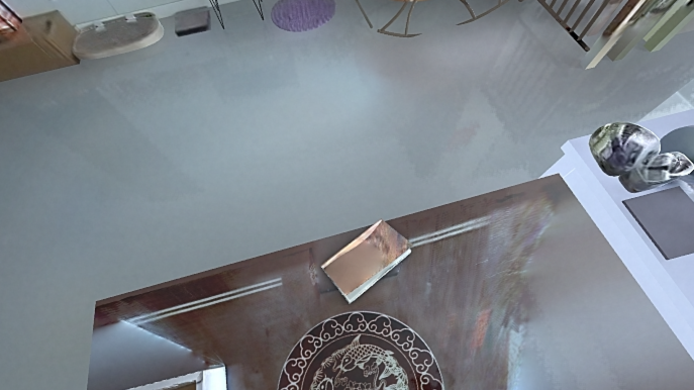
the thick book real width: 12.3 cm
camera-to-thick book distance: 73.3 cm
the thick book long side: 21.6 cm
